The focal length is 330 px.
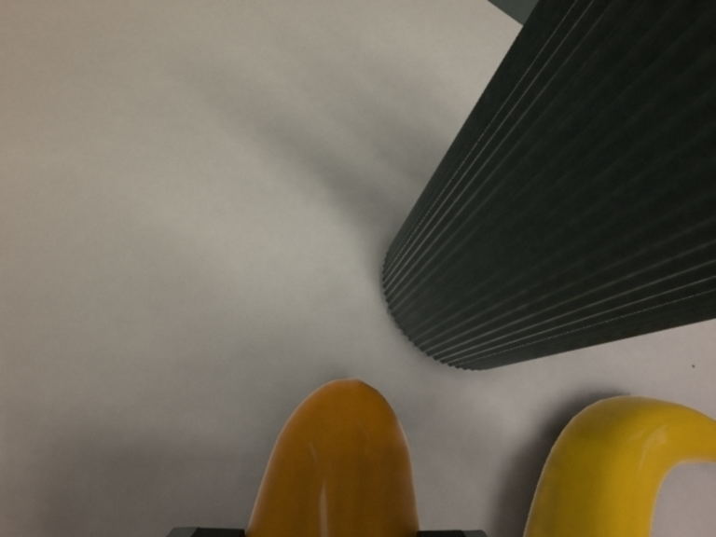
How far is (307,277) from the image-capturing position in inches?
6.99

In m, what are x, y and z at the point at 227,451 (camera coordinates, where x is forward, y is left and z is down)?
(0.139, 0.056, 0.078)

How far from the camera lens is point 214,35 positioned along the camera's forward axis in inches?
9.41

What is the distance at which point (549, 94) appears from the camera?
0.216ft

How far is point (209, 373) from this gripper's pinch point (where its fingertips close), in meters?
0.100

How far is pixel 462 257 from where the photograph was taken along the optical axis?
0.105 meters

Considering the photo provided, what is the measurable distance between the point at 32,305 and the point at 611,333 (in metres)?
0.224

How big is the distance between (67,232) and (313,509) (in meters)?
0.180

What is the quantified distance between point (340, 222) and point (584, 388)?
0.167 metres

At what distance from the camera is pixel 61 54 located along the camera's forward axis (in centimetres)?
20.5

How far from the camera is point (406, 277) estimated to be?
0.476 feet

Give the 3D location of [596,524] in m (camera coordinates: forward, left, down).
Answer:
(0.119, -0.087, 0.094)

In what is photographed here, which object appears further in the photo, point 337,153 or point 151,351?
point 337,153

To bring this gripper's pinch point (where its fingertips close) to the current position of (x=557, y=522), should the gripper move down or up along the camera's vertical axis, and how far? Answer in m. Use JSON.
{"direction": "down", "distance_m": 0.032}

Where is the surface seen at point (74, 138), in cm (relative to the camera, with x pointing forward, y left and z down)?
(18.4, 16.0, -7.3)

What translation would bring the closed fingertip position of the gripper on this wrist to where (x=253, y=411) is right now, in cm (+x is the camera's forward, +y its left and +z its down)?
(7.4, 4.1, -0.1)

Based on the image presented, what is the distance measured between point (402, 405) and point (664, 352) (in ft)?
0.574

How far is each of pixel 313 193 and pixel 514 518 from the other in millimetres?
195

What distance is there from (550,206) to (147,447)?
16.7 cm

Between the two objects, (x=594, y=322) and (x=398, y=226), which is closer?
(x=594, y=322)

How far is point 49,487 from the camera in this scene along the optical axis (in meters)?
0.124

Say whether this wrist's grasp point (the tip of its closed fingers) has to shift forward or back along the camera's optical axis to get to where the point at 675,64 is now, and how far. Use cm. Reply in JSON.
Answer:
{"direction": "back", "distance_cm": 2.6}

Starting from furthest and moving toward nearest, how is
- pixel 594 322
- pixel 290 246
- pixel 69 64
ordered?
1. pixel 69 64
2. pixel 290 246
3. pixel 594 322

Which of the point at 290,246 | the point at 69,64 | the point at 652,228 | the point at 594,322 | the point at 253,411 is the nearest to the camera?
the point at 652,228

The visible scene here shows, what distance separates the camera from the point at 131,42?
0.724ft

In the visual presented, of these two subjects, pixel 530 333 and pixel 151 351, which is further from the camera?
pixel 151 351

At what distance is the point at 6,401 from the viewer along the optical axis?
0.431 feet
